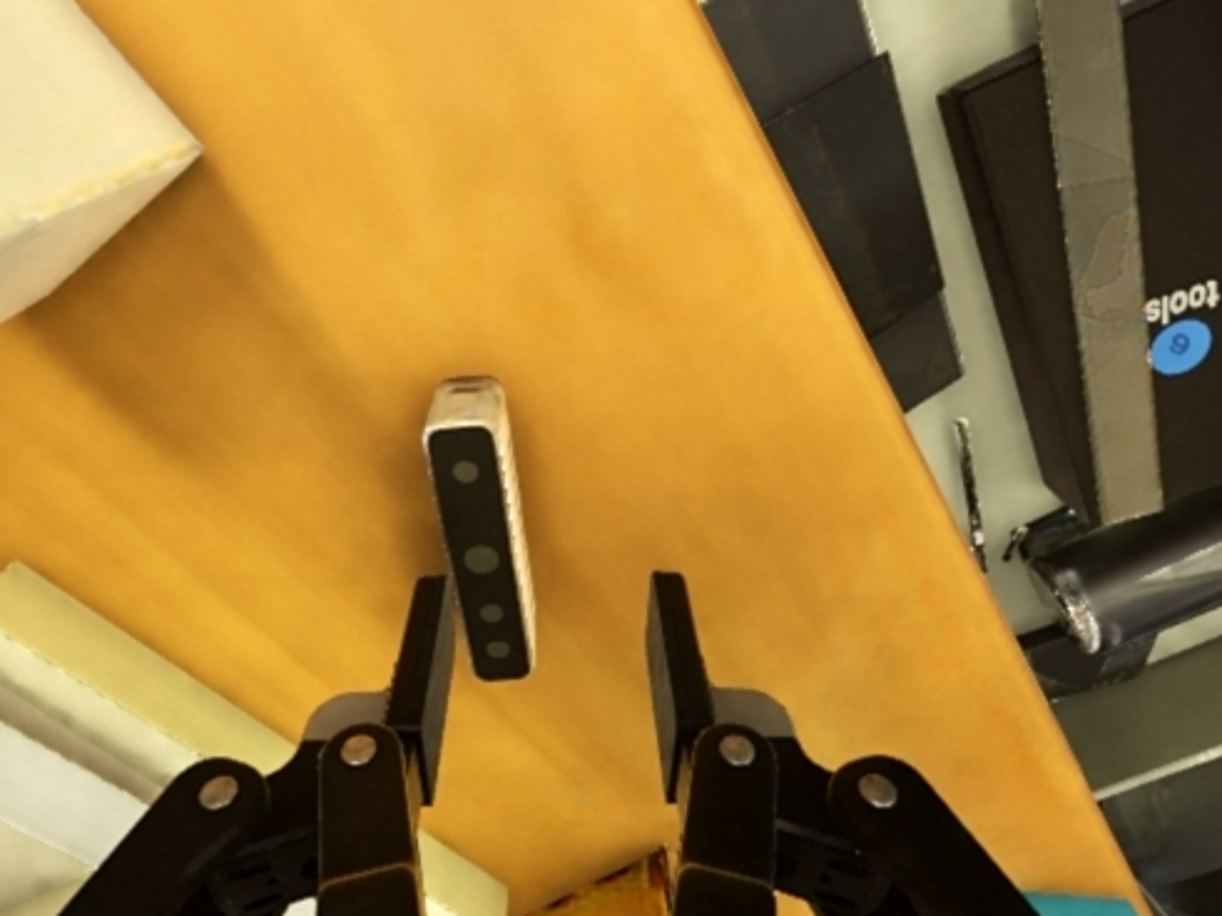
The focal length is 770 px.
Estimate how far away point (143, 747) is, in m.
0.227
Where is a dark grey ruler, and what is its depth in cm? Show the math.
Pixel: (1088, 177)
Opposite edges: (1053, 141), (1131, 133)
Span in pixels = sqrt((1131 - 1053)^2 + (141 - 133)^2) = 78 px
True span ≈ 2.8 cm
Distance = focal length * true span / span in pixels = 770 * 2.8 / 78 = 27.6 cm
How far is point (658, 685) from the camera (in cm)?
14.0
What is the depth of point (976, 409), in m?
0.378
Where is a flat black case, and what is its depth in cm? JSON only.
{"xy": [986, 250], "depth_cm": 32.3}
